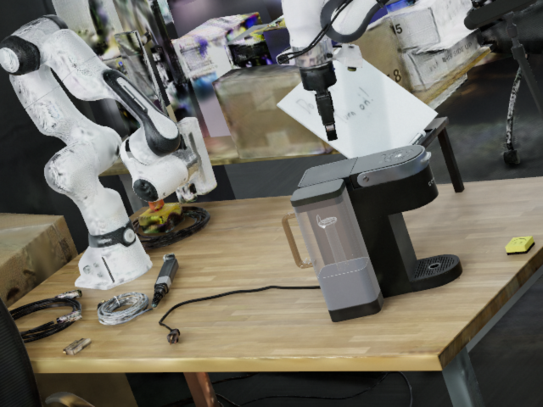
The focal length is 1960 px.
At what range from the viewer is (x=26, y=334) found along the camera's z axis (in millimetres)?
5012

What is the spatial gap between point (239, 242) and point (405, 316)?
0.91 metres

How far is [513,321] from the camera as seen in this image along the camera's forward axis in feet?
19.50

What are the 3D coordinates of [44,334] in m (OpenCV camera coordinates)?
(-0.573, 0.331, 4.943)

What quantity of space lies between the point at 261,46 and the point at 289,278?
1.05 metres

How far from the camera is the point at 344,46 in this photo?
4.28 m

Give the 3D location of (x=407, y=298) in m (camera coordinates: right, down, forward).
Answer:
(0.308, 0.216, 4.422)

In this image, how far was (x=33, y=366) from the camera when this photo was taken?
15.859 ft

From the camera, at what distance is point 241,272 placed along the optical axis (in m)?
4.92

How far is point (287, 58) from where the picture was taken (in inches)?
167.20

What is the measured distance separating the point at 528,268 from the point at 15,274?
1589 millimetres

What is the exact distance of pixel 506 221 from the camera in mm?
4665

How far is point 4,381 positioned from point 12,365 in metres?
0.04

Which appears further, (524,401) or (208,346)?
(524,401)

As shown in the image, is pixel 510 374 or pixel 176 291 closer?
pixel 176 291

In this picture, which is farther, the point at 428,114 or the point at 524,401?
the point at 524,401

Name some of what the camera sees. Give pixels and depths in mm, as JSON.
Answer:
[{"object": "clear water reservoir", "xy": [327, 225], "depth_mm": 4333}, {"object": "black coffee machine", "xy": [403, 182], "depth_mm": 4341}, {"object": "grey coiled cable", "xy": [136, 304], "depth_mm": 4880}, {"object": "water reservoir lid", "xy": [338, 188], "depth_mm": 4306}, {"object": "slotted drip tray", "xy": [451, 258], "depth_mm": 4482}, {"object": "coiled black cable", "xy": [30, 307], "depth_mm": 5135}]

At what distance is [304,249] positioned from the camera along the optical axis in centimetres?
493.2
